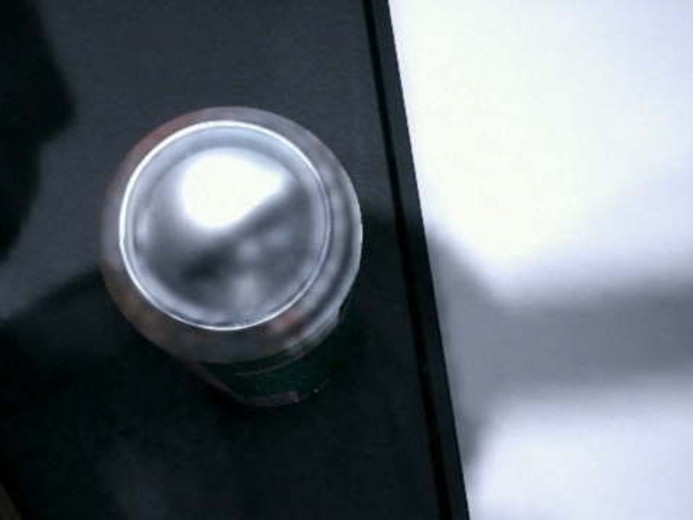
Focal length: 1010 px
(1) From this vantage point, how far off is the green can at (251, 305)?
Solution: 8 inches
(2) If I'm looking through this camera, how far away is pixel (653, 74)?
Solution: 14 inches
(3) I want to know how far pixel (493, 136) is from the camera.
Solution: 13 inches
(4) Compute the depth of pixel (608, 341) in camera coordinates.
Solution: 13 inches
(5) Which is further off, pixel (184, 200) or pixel (560, 415)?
Solution: pixel (560, 415)
(6) quick q: pixel (371, 224) under 7 inches from the cam? Reply YES or NO.
Solution: NO
(7) How far away does pixel (100, 369) sit from the point where this was shot?
Solution: 12 inches
